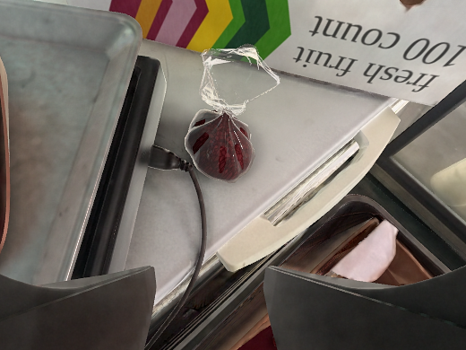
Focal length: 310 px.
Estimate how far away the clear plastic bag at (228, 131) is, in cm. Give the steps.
Real size ≈ 12.6 cm
Opposite edges: (219, 180), (245, 44)
Size in pixels = √((245 − 219)² + (180 − 44)²) = 138 px
Depth = focal length × real size / size in pixels = 310 × 12.6 / 138 = 28.3 cm
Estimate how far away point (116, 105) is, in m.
0.197
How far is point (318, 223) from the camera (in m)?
0.394
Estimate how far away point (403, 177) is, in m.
1.203
